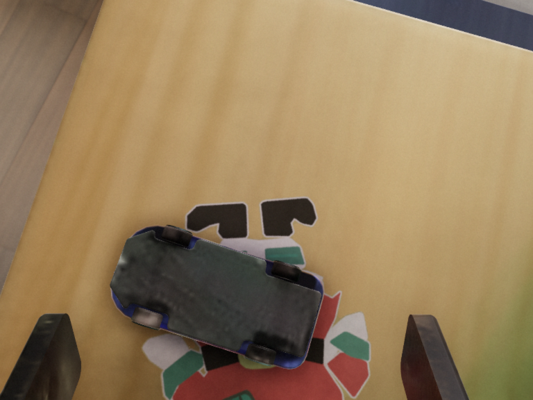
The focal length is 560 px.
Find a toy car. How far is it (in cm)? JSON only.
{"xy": [239, 314], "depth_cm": 17.9}
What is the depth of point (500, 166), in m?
0.221
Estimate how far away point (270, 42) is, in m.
0.223
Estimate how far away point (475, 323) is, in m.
0.208
